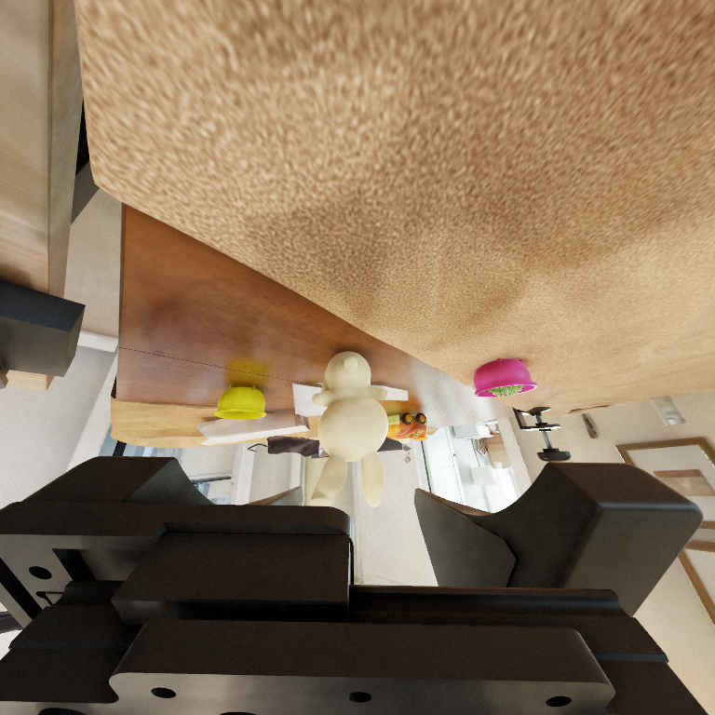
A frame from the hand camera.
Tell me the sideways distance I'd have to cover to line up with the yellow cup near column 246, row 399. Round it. 14 cm left
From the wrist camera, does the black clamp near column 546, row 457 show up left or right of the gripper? right
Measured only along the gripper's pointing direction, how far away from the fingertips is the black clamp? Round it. 19 cm
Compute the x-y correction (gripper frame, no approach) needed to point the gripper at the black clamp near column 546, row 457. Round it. 31 cm right, 15 cm down
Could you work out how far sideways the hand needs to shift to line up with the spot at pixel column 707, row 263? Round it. 20 cm right
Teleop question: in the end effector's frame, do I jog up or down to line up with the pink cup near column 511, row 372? up
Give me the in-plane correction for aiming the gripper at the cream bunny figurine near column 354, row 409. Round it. 0 cm left, 3 cm up
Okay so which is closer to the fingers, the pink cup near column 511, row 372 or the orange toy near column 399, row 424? the pink cup
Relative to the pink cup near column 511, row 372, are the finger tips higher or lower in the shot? lower
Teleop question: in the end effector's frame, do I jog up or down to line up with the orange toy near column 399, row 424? down
